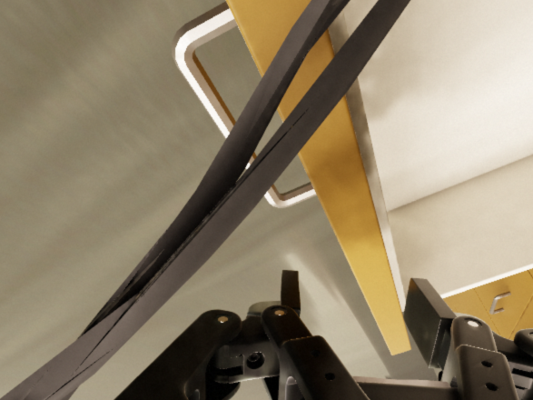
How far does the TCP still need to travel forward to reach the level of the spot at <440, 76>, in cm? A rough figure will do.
13 cm in the pointing direction.
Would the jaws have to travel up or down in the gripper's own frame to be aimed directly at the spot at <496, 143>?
Shift up.
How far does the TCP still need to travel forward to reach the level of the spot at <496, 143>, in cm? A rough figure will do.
19 cm in the pointing direction.
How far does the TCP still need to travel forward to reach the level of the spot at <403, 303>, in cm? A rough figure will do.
13 cm in the pointing direction.
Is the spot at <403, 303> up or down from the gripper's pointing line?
Move the gripper down.
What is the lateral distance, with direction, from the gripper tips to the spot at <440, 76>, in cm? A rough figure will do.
It's 7 cm to the right.
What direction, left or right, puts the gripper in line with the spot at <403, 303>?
My answer: right.
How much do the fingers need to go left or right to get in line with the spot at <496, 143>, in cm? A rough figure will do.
It's 15 cm to the right.
